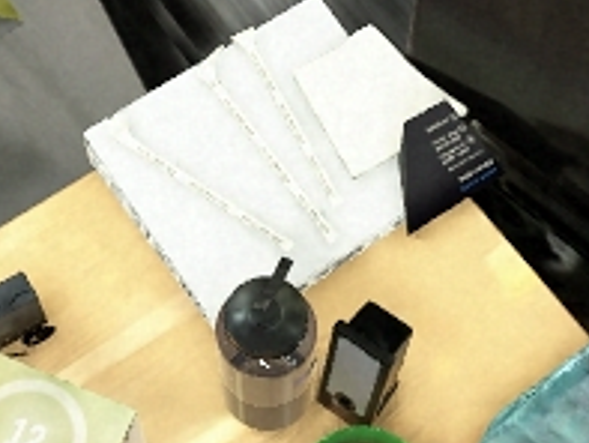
distance from camera to the white rectangular slab located at (381, 94) - 1.45 m
pixel (420, 154) depth (from camera) - 1.39 m
camera depth of pixel (429, 390) - 1.37 m
camera range to pixel (91, 178) - 1.47 m
pixel (512, 333) camera depth - 1.40 m
line length pixel (91, 178) to the white rectangular slab located at (381, 94) - 0.32 m
pixel (40, 67) depth - 2.68 m
pixel (500, 369) camera depth - 1.38 m
